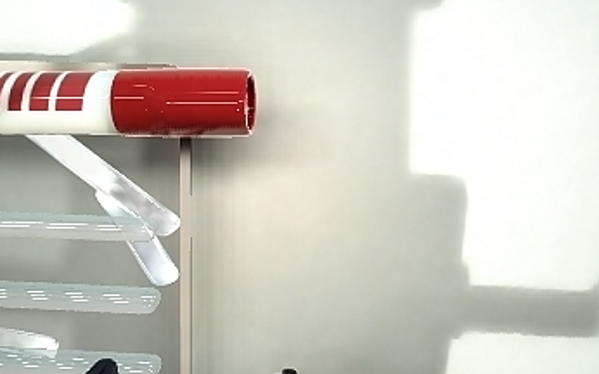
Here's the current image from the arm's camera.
If I drew a straight line from the red marker at pixel (186,99) to the spot at (251,52), how long would it be?
[A] 0.072 m
[B] 0.149 m
[C] 0.034 m
[C] 0.034 m
Along the camera's viewing axis, how much farther is the spot at (251,52) than the red marker at pixel (186,99)?
[A] 0.028 m
[B] 0.044 m
[A] 0.028 m
Depth estimate for the spot at (322,305), please.
[A] 0.258 m
[B] 0.176 m
[C] 0.379 m
[B] 0.176 m
What's the 3D distance the spot at (322,201) to the spot at (416,109)?
[A] 0.034 m
[B] 0.022 m
[C] 0.078 m
[D] 0.051 m
[A] 0.034 m
how far away is the spot at (322,201) from the camera in this shot
[A] 0.120 m
[B] 0.170 m
[B] 0.170 m
